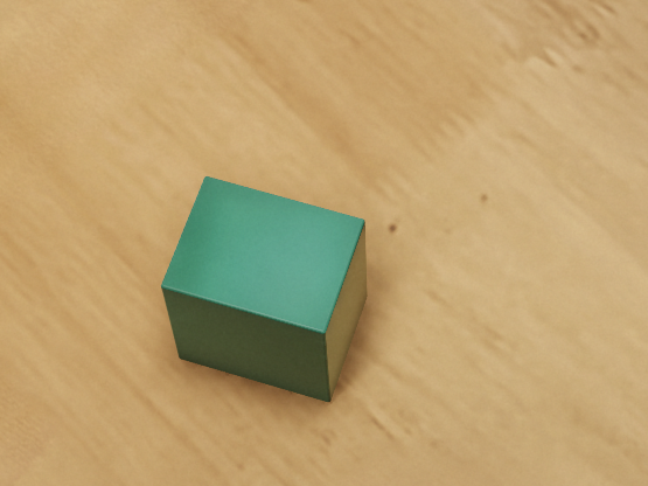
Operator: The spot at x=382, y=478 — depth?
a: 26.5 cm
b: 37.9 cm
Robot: b
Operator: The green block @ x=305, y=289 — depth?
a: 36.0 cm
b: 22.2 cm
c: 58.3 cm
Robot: a
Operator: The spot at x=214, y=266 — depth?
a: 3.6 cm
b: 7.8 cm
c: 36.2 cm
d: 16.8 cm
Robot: c
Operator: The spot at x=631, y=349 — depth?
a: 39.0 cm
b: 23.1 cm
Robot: a
